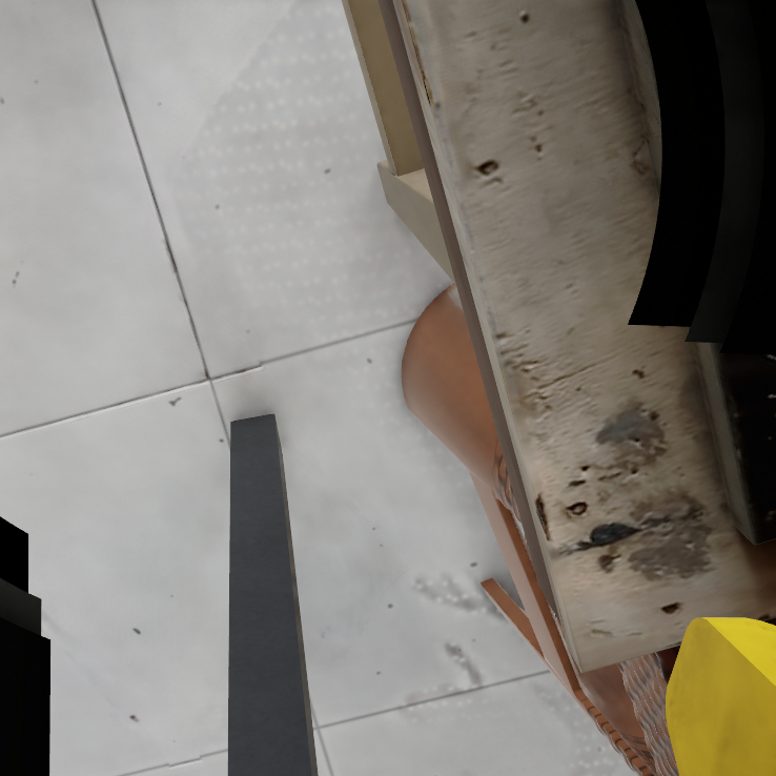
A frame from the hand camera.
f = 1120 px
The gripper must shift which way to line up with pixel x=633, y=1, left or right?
right
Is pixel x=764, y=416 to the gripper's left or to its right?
right
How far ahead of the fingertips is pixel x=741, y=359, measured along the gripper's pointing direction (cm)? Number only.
20.0
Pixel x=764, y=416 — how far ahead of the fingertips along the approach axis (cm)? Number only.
19.4
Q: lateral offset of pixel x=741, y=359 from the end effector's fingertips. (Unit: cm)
14.2 to the right
